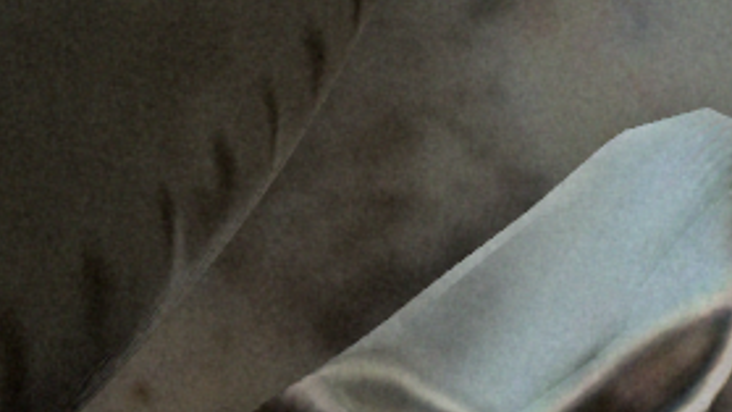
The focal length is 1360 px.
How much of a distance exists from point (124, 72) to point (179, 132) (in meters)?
0.011

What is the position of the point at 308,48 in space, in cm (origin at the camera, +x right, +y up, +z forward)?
(-0.6, 1.7, 15.1)

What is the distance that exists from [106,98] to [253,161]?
0.029m

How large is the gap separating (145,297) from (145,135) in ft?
0.049

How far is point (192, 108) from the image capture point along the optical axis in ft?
0.423

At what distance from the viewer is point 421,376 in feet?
0.548

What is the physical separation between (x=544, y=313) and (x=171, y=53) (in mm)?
68

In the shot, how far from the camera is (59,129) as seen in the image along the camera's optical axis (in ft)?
0.360

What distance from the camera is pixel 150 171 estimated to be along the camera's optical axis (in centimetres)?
12.3

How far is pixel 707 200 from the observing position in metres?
0.170

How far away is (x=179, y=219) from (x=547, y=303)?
60mm

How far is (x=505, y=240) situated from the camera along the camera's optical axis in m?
0.171

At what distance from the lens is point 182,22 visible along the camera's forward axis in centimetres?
12.7

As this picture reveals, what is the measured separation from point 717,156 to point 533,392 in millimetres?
38

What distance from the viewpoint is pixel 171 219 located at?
12.7 cm

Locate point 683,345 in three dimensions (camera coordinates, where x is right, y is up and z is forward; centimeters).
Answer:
(3.9, -1.7, 16.7)

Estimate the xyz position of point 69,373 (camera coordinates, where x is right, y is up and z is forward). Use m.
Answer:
(-0.024, -0.014, 0.117)

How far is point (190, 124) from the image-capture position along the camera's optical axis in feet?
0.422
